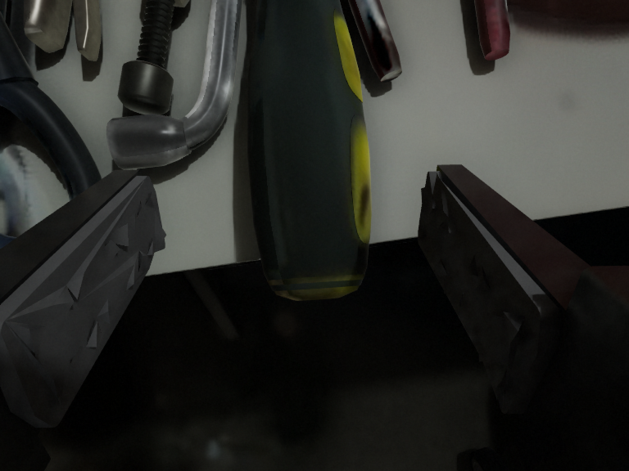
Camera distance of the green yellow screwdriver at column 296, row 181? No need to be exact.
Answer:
4 inches.
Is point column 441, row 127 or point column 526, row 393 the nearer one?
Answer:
Point column 526, row 393 is in front.
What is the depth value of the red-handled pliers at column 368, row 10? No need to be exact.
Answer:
I'd estimate 5 inches.
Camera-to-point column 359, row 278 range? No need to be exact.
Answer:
Around 4 inches.
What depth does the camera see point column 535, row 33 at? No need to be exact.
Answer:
I'd say 5 inches.
